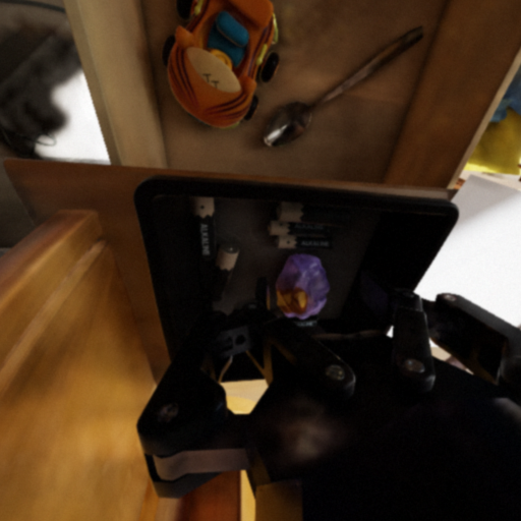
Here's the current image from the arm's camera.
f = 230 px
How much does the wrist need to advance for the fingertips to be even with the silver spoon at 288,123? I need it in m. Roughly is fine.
Approximately 0.16 m.

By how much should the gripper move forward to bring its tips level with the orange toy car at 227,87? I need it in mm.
It's 87 mm.

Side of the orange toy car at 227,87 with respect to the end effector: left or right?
Left, I think.

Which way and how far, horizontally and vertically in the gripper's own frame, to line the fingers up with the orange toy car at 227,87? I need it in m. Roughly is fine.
Shift 0.07 m left and 0.15 m up.

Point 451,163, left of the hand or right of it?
Hmm, right.

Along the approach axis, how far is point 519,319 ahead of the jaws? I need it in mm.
I'd say 98 mm.

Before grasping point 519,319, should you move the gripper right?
yes

